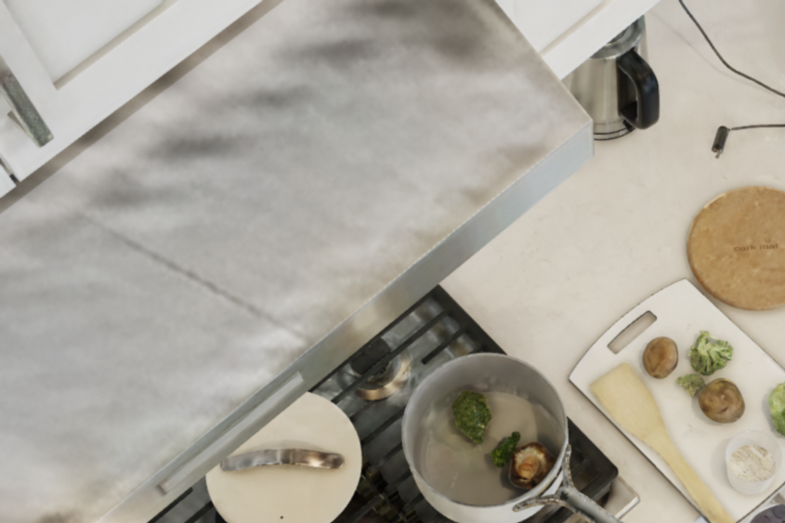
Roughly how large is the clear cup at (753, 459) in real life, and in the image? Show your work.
True size ≈ 8.4 cm
Edges: (753, 429), (753, 493)
Apparent size = 493 - 429 = 64 px
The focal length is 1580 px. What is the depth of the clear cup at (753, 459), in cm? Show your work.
Depth = focal length * true size / apparent size = 1580 * 8.4 / 64 = 207.4 cm
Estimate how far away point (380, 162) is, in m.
1.229
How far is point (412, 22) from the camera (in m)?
1.245
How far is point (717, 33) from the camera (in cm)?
227.4
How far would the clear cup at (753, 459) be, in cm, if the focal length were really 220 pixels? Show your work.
Depth = focal length * true size / apparent size = 220 * 8.4 / 64 = 28.9 cm
